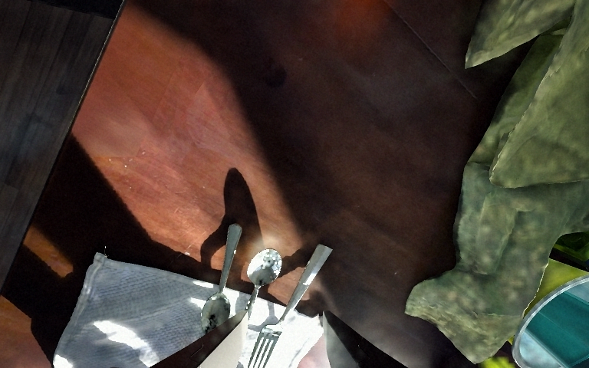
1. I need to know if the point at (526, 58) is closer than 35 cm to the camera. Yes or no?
Yes
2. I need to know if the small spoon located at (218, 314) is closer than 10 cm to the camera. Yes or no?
No
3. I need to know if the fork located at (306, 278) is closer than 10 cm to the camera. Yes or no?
No
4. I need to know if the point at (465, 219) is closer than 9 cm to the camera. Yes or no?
No
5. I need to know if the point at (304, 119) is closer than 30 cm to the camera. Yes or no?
Yes
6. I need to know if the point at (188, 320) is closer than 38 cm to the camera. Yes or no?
Yes
